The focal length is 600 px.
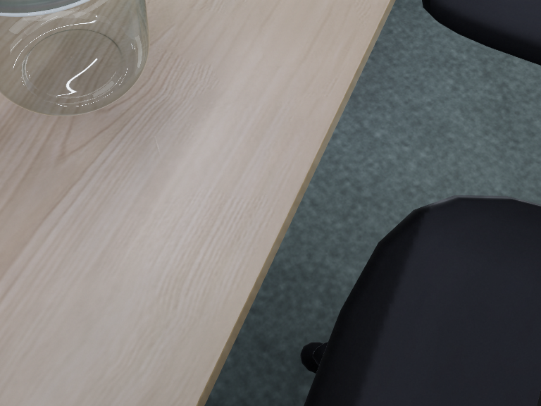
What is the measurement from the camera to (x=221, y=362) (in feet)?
0.74

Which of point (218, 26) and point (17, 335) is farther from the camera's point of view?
point (218, 26)

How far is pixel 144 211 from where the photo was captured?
25.0cm

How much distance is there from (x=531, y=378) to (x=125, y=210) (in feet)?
0.92

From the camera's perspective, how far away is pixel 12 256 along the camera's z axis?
0.24m

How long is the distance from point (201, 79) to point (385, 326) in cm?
21.0

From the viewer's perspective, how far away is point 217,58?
296mm

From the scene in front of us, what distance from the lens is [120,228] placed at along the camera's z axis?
0.24 m

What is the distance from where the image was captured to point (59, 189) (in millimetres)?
254

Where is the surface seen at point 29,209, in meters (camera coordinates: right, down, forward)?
(-0.100, 0.003, 0.248)

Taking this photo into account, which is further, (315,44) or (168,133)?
(315,44)

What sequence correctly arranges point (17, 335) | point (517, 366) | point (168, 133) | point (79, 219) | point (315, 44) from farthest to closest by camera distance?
point (517, 366) > point (315, 44) > point (168, 133) > point (79, 219) > point (17, 335)

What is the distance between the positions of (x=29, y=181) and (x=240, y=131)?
9.4 cm

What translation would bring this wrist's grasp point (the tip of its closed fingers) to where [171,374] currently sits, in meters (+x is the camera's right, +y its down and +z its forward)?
(-0.034, 0.026, 0.110)

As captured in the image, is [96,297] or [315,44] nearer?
[96,297]

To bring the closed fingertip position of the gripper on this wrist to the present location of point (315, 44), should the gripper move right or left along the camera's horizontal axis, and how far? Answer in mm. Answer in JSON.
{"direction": "right", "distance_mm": 25}

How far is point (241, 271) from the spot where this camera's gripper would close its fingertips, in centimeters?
13.2

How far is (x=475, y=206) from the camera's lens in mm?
455

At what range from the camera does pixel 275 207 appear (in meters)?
0.25

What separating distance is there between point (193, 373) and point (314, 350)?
0.57 m

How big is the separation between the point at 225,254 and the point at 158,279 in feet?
0.09

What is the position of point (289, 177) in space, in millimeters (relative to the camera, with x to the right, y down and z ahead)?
(8, -11, 262)

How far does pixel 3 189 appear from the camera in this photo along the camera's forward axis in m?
0.25

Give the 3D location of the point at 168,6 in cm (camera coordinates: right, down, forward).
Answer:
(-5.3, -10.3, 31.3)

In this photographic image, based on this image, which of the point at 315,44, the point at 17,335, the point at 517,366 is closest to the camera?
the point at 17,335

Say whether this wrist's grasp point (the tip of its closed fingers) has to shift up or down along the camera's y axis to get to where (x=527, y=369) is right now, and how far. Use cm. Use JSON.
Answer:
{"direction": "down", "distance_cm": 7.0}

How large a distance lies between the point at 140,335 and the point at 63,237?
0.176 ft
